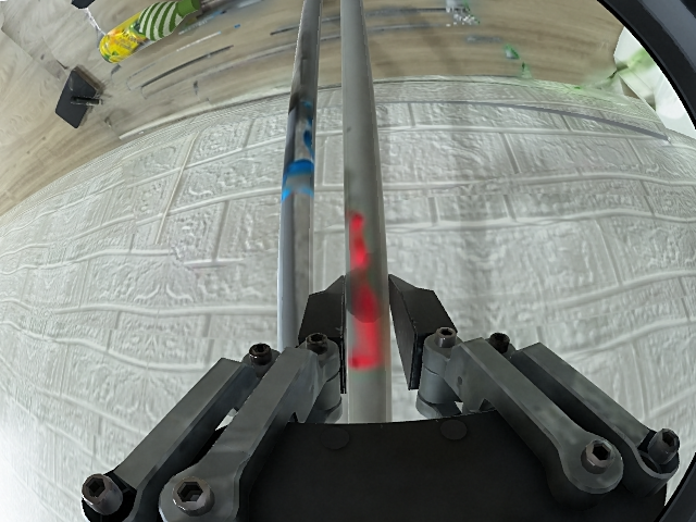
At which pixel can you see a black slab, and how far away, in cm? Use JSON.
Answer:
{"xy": [76, 99], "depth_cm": 32.8}

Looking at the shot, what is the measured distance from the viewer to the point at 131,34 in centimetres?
24.3

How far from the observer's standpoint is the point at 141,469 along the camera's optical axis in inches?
1.06

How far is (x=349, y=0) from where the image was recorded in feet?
0.565

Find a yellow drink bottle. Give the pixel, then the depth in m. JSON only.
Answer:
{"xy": [151, 32], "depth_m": 0.251}

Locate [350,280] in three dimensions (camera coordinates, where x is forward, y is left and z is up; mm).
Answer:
(124, -1, -8)

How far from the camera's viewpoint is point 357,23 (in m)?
0.163

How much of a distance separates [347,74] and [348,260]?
110 millimetres

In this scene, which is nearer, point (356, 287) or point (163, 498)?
point (163, 498)

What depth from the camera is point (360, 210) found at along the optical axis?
12.8 cm

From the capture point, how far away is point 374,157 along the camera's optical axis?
136 millimetres

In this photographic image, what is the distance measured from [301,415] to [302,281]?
0.133 m

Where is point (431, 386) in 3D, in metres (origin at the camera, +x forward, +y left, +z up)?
(0.068, -0.021, -0.031)

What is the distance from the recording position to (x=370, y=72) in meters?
0.154

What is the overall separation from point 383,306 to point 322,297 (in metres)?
0.033

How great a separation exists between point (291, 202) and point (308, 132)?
0.060 meters

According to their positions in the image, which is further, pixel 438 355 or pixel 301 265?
pixel 301 265

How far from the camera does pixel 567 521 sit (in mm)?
22

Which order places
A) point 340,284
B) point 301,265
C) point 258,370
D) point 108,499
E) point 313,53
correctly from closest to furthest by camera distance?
point 108,499 → point 258,370 → point 340,284 → point 301,265 → point 313,53
